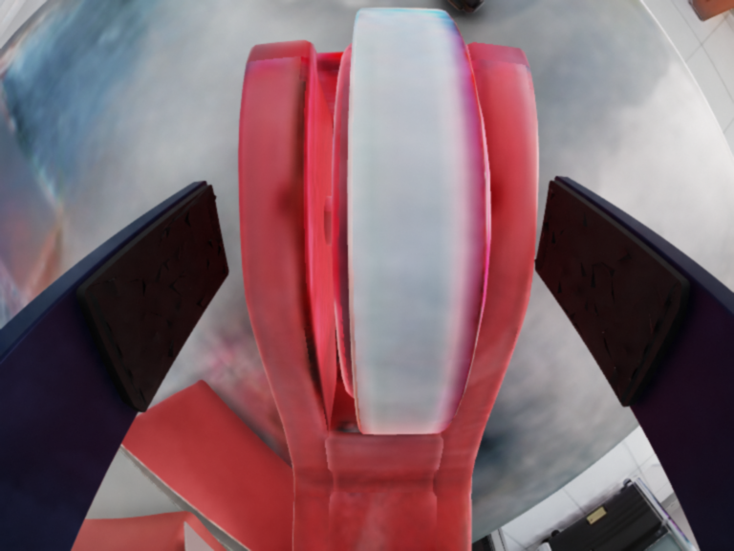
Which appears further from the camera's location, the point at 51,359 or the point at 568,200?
the point at 568,200

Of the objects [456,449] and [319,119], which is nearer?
[319,119]

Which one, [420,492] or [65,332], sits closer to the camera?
[65,332]

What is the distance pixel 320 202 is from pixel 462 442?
7.4cm

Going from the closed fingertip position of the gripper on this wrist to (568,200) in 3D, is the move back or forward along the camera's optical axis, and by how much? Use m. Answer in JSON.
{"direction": "back", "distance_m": 0.017}

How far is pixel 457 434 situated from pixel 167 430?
0.303 ft

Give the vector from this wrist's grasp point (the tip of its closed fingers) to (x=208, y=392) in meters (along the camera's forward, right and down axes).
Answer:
(0.059, -0.073, 0.064)

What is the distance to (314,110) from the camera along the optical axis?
6.5 cm

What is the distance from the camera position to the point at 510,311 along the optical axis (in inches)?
2.53

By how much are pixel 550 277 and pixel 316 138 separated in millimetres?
63

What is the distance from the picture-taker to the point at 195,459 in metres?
0.106

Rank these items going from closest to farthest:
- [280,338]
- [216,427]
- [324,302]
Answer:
[280,338] → [324,302] → [216,427]

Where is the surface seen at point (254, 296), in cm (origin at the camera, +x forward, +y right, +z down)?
(6.3, -2.0, 0.4)

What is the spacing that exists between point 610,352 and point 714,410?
1.01 inches

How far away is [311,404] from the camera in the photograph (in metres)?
0.085

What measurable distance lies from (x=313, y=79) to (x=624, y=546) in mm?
1604

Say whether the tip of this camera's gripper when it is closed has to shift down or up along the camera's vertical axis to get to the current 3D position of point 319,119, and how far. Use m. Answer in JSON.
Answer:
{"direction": "up", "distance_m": 0.021}

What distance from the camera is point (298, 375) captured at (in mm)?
77

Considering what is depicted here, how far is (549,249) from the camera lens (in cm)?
8.5

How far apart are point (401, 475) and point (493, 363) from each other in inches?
2.10

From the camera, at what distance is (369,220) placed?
0.034 m

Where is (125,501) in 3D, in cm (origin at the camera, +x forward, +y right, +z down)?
(8.7, -7.7, 7.2)

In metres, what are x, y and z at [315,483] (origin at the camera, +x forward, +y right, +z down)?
(0.103, -0.016, 0.064)

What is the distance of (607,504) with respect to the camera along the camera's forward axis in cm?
108.6

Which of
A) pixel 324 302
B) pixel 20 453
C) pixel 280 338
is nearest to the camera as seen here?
pixel 20 453

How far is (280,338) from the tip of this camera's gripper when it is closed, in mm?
38

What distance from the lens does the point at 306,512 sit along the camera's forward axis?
97 millimetres
